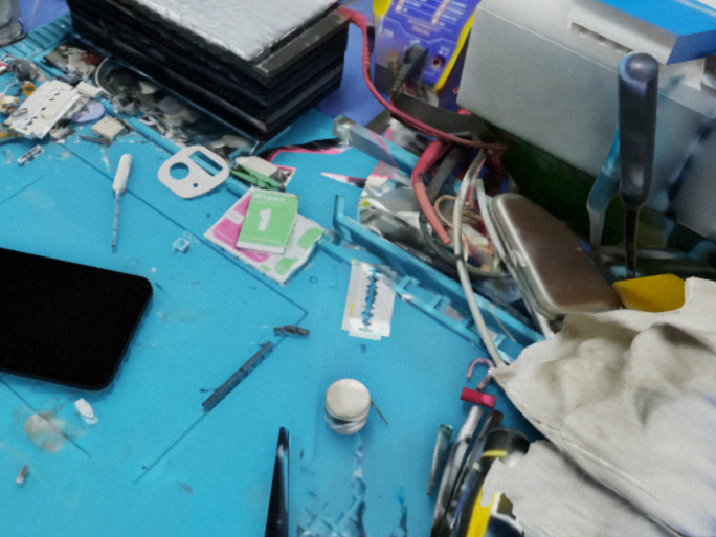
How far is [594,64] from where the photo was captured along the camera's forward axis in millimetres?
341

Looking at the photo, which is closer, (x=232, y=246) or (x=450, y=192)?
(x=232, y=246)

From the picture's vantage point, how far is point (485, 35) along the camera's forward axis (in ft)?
1.21

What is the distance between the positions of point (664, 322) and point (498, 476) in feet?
0.29

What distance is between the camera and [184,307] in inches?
14.67

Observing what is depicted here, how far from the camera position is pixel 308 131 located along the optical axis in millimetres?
455

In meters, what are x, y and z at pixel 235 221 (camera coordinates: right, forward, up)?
(-0.061, 0.403, 0.024)

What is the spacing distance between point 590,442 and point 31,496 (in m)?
0.21

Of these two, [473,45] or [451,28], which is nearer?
[473,45]

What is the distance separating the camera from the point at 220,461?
0.33 meters

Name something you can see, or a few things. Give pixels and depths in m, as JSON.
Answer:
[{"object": "short cylinder", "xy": [342, 400], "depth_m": 0.328}, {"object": "wipe sachet", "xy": [256, 233], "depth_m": 0.397}, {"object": "bronze phone", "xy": [540, 264], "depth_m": 0.372}, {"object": "black phone", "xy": [75, 321], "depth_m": 0.354}]

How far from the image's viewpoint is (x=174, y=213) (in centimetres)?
40.9

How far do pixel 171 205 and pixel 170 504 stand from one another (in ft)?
0.53

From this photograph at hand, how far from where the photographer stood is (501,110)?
0.39 meters

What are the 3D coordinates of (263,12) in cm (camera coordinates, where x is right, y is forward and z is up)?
(-4.9, 41.6, 13.2)

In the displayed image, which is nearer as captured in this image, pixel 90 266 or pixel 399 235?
pixel 90 266

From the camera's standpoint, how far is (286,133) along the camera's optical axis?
45.3 centimetres

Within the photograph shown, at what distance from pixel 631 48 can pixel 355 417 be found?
0.19 metres
